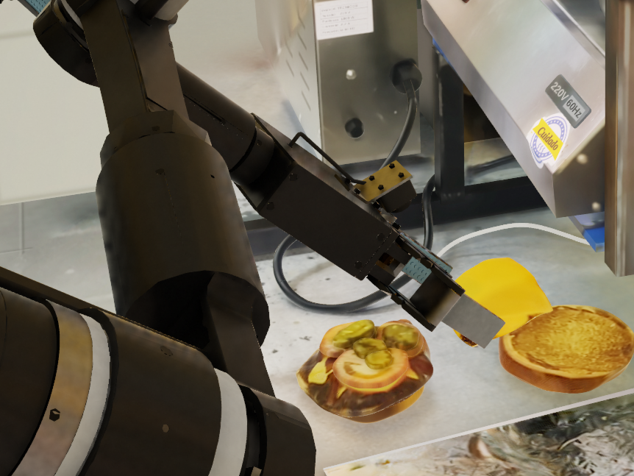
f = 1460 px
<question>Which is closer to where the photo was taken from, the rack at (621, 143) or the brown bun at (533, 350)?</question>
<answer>rack</answer>
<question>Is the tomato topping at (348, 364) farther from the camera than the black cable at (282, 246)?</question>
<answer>nope</answer>
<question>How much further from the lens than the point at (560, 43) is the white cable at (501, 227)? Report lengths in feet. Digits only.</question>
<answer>1.1</answer>
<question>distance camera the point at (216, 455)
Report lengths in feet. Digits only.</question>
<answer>1.7</answer>
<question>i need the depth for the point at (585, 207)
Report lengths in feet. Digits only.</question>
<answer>3.7</answer>
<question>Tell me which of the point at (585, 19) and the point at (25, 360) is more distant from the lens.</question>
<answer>point at (585, 19)</answer>
